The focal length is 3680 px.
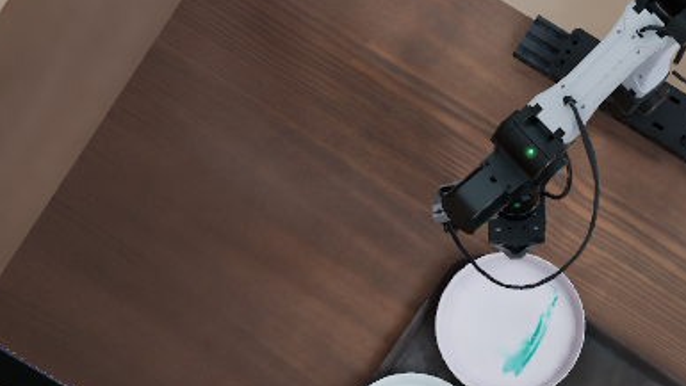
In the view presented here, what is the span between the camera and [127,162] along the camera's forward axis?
4.602 metres

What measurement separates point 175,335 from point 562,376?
481mm

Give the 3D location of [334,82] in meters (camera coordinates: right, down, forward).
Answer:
(-0.011, -0.139, 4.641)

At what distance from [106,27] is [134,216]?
1.144 feet

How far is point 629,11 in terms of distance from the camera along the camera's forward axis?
419.8 centimetres

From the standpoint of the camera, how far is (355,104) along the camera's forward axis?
15.210ft

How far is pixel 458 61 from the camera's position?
465.6 centimetres

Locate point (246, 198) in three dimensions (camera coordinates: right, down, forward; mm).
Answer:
(-120, 7, 4601)

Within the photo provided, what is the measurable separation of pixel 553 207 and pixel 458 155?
0.135 meters

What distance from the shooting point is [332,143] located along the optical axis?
15.167 feet

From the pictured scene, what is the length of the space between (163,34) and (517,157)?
599 millimetres

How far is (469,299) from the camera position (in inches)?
179.92

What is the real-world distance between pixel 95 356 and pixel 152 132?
0.295 meters

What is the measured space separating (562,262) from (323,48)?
0.405 m

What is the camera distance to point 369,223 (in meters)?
4.603

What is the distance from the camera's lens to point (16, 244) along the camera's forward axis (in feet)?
14.922

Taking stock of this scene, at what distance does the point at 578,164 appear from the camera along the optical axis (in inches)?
182.50

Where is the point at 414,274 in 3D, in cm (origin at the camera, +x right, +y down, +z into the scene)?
(8.9, 10.2, 459.1)
